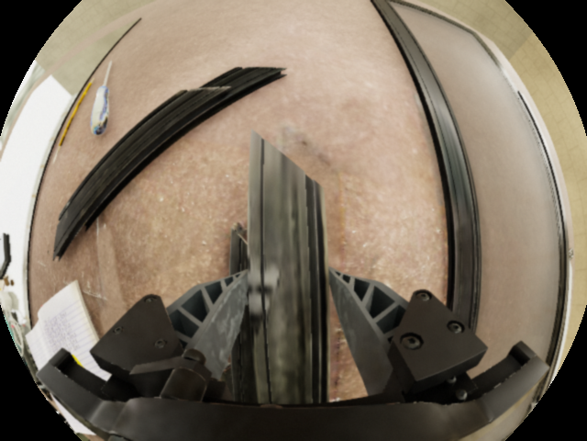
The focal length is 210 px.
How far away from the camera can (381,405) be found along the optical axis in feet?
0.049

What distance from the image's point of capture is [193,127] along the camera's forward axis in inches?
7.57

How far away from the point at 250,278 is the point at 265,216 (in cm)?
3.5

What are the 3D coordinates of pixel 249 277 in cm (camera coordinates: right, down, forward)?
(-2.4, 3.1, 11.0)

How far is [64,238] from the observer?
0.144 m

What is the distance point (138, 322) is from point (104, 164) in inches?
8.80

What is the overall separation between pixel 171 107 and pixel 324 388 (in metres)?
0.272

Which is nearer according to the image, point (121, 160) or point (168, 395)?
point (168, 395)

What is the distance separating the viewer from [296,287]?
0.109 m

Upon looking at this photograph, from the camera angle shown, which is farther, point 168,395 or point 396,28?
point 396,28

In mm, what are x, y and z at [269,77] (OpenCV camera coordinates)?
(-28, -164, 203)

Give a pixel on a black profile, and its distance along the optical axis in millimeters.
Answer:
(202,102), 173 millimeters

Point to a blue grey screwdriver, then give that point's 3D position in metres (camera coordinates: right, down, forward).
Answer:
(102,111), at (-0.271, -0.154, 0.180)

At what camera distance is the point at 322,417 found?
1.3 cm

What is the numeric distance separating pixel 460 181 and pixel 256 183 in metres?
0.208

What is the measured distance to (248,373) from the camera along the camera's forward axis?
13.8 cm

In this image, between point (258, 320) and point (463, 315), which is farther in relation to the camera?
point (463, 315)

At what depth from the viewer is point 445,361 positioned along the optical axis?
0.029 m

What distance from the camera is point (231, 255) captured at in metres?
0.157

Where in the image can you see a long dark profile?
[281,193]
